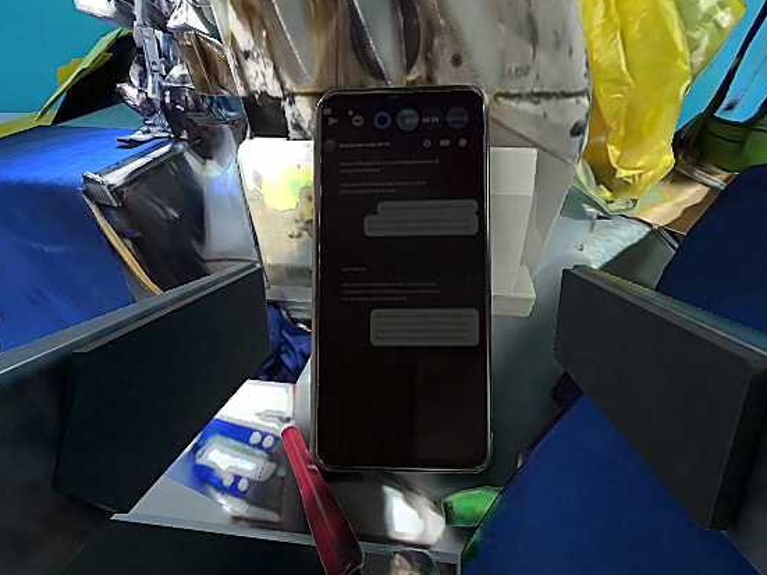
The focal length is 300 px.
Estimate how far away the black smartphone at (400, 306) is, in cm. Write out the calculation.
Actual size ≈ 16.2 cm
Opposite edges: (400, 86), (400, 471)
Size in the image = 471 - 86 = 385 px
Distance from the camera = focal length · actual size / size in the image = 300 · 16.2 / 385 = 12.6 cm
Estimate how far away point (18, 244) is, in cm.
13.5
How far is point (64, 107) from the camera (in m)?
0.393
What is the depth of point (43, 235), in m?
0.132
